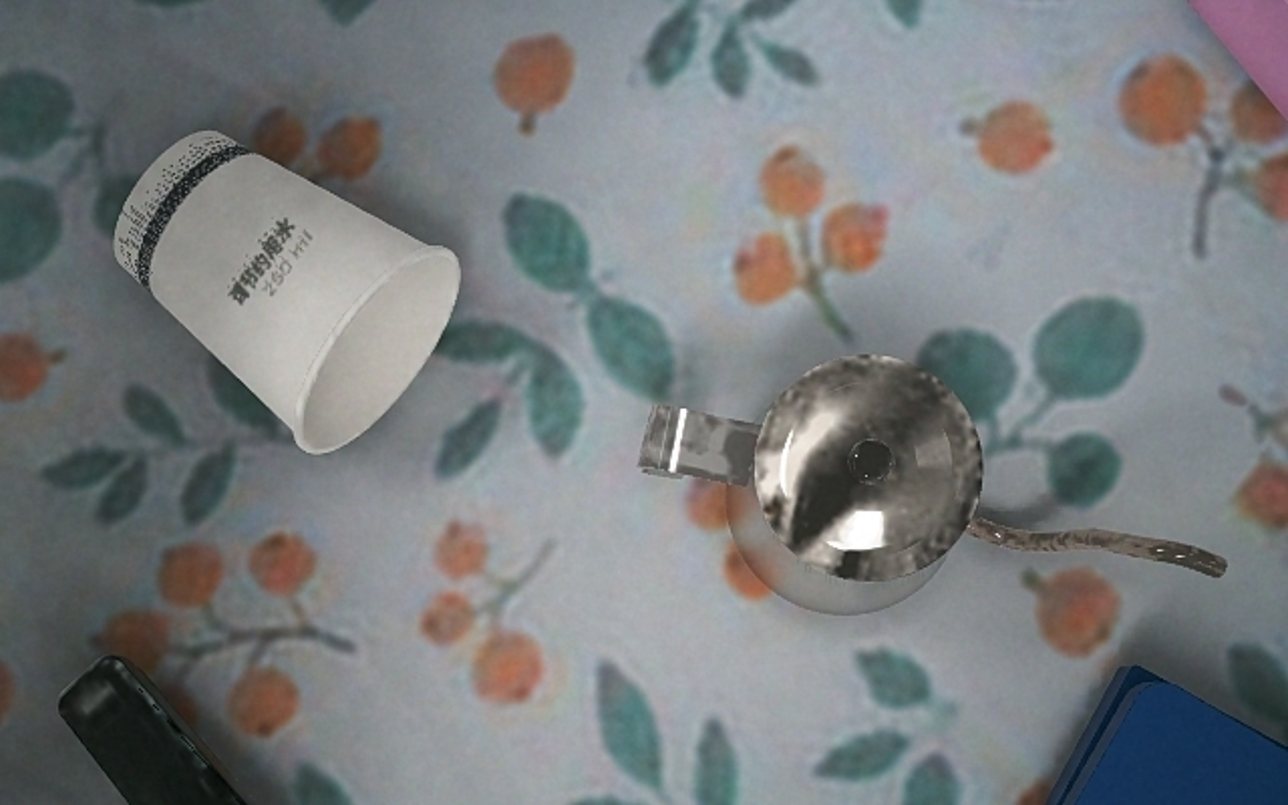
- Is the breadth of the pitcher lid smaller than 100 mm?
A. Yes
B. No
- A. Yes
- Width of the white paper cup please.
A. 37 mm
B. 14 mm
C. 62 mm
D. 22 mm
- C. 62 mm
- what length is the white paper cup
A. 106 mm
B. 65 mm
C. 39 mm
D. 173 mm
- A. 106 mm
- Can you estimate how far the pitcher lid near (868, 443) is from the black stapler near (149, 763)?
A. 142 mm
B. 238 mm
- B. 238 mm
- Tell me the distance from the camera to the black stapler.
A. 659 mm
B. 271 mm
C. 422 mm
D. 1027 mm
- A. 659 mm
